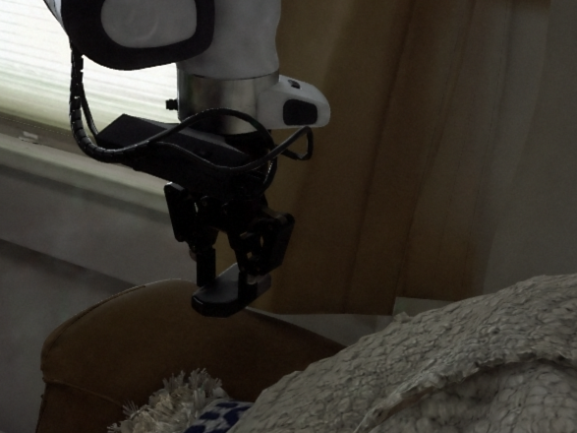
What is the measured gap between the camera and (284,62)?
77.0 cm

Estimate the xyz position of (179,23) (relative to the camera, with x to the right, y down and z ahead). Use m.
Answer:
(-0.081, -0.143, 0.561)

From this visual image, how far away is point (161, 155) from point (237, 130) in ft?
0.241

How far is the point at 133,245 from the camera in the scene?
1.135 m

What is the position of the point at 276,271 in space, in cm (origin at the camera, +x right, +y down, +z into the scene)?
(-1.3, 5.9, 80.4)

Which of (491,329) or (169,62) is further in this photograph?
(169,62)

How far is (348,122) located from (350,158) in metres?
0.039

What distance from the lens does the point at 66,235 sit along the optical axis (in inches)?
46.66

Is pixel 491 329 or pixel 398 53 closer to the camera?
pixel 491 329

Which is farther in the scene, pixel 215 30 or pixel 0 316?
pixel 0 316

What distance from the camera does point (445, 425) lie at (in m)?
0.393

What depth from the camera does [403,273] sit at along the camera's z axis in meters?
0.875

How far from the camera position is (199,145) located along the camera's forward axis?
1.928ft

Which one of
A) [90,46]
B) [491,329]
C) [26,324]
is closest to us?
[491,329]

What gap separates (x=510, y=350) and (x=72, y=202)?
906 mm

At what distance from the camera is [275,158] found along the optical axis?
0.542 meters

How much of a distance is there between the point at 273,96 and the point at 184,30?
9.8cm

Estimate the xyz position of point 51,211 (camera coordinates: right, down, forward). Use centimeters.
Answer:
(-37.1, -0.8, 118.9)

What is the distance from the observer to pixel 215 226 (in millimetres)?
704

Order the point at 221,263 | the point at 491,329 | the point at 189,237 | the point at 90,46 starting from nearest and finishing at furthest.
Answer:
the point at 491,329 < the point at 90,46 < the point at 189,237 < the point at 221,263

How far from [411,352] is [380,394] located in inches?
1.39

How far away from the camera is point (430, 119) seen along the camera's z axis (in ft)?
2.598

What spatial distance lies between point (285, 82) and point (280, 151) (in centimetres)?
15.7
